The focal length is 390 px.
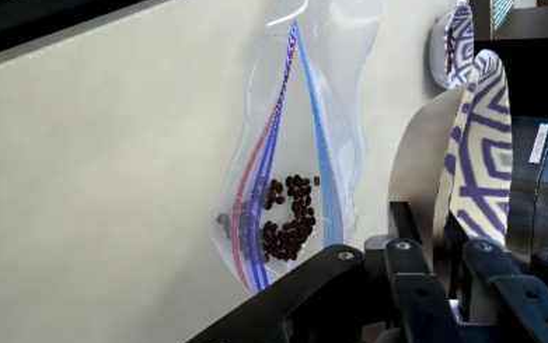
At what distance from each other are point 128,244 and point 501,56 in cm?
71.2

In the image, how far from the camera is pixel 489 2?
2.055 ft

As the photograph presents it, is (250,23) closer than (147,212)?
No

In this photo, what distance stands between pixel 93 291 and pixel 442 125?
0.206 metres

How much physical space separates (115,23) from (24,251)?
12.2cm

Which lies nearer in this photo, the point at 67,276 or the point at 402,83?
the point at 67,276

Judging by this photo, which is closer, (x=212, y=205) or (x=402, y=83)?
(x=212, y=205)

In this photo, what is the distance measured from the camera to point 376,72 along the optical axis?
43.5 centimetres

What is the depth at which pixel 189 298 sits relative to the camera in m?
0.291

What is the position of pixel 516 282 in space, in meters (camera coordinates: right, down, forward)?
(0.059, 0.027, 0.090)

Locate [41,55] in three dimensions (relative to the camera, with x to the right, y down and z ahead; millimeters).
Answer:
(-107, -56, 198)

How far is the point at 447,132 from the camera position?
14.9 centimetres

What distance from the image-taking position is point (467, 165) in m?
0.241

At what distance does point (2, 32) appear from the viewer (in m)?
0.236

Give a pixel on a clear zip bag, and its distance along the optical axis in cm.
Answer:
(309, 133), 35.2 cm

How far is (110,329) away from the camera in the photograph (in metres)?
0.251

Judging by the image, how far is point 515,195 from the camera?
46.5 centimetres

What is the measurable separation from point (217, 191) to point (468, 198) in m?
0.174
